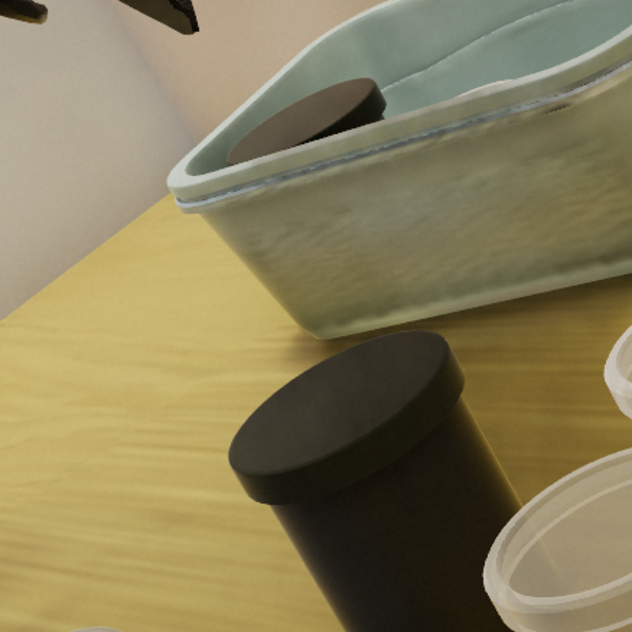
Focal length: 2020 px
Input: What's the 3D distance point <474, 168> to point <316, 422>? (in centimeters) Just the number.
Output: 19.2
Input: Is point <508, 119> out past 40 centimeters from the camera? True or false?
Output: true
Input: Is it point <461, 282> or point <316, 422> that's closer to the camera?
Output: point <316, 422>
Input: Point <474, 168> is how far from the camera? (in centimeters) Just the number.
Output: 66.6
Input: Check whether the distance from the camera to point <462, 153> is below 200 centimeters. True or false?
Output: true
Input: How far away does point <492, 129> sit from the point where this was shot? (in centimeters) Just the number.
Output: 64.4
